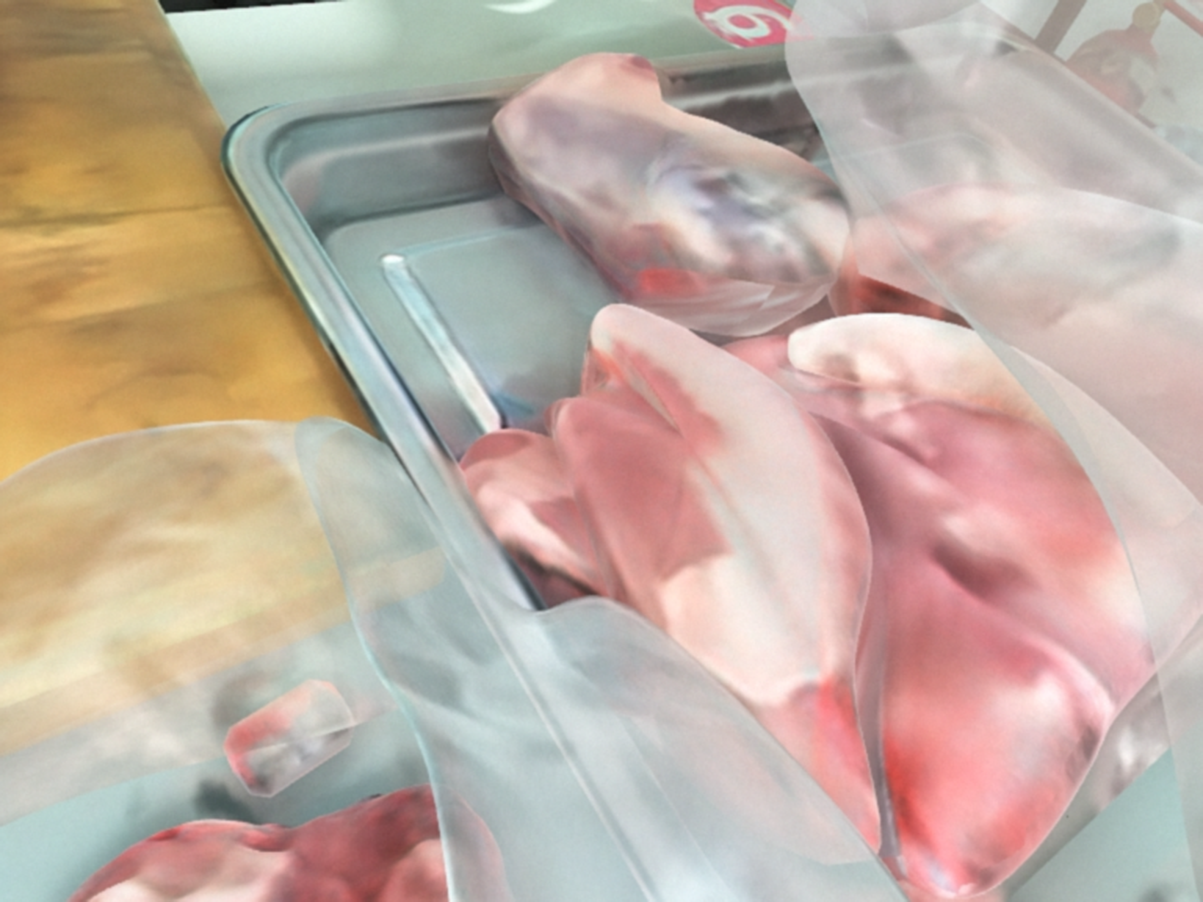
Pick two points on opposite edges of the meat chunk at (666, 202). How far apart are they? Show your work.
Physical span ≈ 13.7 cm
Edges: (507, 101), (820, 300)
Apparent span = √((820 - 507)² + (300 - 101)²) = 371 px
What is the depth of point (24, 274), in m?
0.24
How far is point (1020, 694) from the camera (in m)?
0.20
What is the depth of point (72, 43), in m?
0.31
